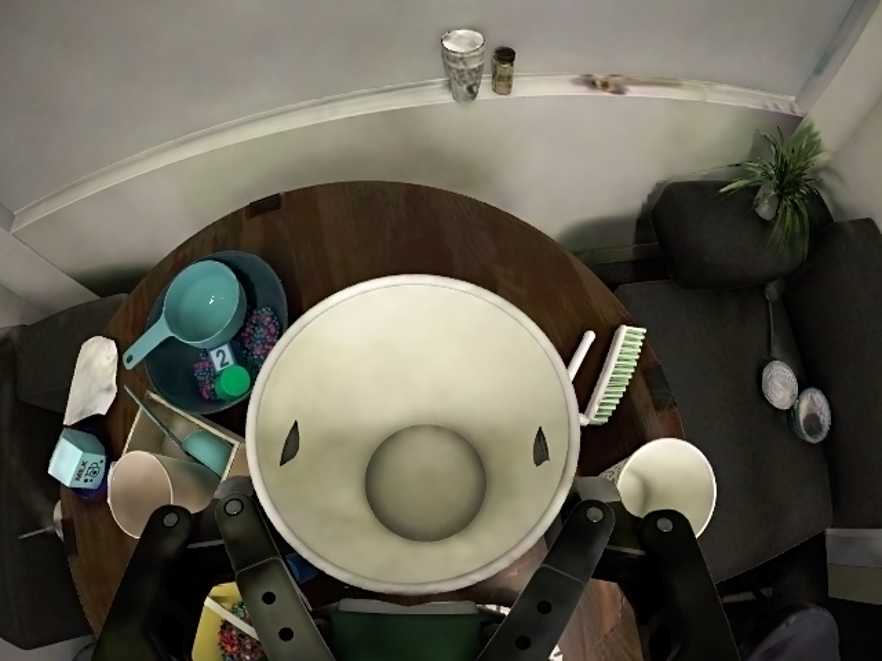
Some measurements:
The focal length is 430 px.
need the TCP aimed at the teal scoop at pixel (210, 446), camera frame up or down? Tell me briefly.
Go down.
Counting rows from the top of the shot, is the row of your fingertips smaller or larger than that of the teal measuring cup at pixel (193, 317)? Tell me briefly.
The row number is larger for the fingertips.
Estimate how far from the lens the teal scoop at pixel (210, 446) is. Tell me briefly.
It's 34.9 centimetres away.
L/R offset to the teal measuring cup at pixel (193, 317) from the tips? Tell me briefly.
About 27.1 centimetres left.
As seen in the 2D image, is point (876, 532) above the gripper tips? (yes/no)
No.
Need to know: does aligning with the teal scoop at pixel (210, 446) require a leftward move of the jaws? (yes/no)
yes
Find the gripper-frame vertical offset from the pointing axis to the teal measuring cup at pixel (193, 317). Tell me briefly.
Go 10.4 centimetres down.
